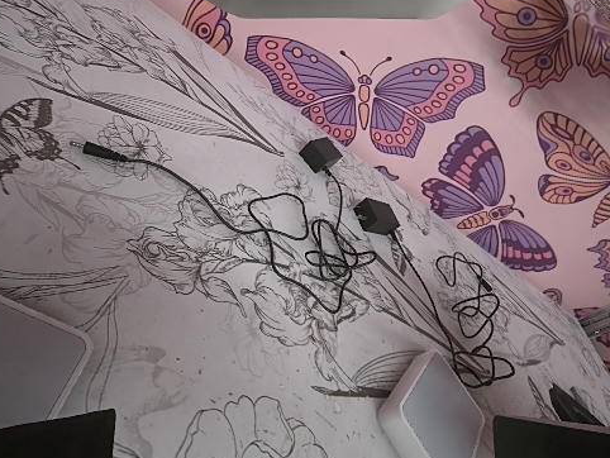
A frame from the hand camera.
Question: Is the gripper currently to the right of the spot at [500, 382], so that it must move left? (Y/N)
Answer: N.

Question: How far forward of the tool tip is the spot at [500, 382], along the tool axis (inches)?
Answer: About 13.4 inches.

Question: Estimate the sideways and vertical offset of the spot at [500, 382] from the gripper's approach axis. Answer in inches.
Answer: Right by 9.4 inches, down by 4.8 inches.

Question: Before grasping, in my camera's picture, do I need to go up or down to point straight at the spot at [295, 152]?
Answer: Up.

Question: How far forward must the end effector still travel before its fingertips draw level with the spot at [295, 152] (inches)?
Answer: About 13.6 inches.

